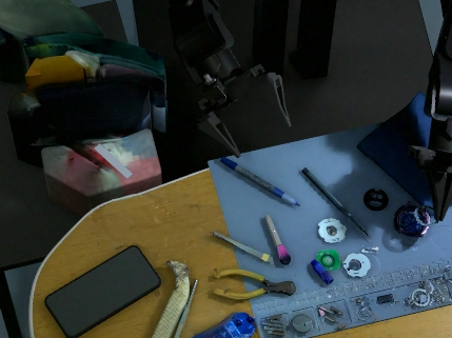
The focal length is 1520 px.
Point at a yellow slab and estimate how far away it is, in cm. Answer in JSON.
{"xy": [55, 71], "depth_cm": 260.5}
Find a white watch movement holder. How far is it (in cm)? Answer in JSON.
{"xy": [328, 230], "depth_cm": 225.8}
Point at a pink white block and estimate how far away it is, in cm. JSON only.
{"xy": [97, 180], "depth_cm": 260.5}
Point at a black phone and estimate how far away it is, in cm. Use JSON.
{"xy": [86, 292], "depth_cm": 219.0}
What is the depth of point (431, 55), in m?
3.178
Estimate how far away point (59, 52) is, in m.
2.666
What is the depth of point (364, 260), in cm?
223.3
